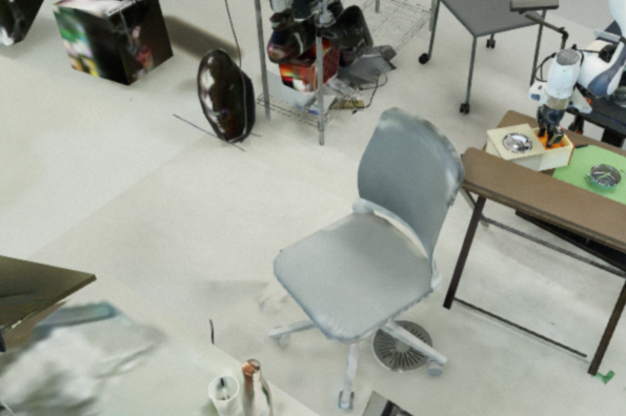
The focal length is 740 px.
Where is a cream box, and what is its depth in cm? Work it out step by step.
Location: (558, 157)
Endpoints: (488, 136), (571, 157)
Span in pixels = √((571 - 488)² + (157 - 136)²) = 86 px
Real span ≈ 29.1 cm
Depth = focal length × real span / span in pixels = 740 × 29.1 / 86 = 250.4 cm
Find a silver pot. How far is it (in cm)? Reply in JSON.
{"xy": [607, 183], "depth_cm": 242.5}
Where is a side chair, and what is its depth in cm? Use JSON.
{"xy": [488, 2], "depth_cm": 370.1}
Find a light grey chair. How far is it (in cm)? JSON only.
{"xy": [354, 260], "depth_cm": 244.3}
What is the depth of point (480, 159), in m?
2.293
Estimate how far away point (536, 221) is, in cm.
322.7
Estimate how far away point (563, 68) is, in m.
2.172
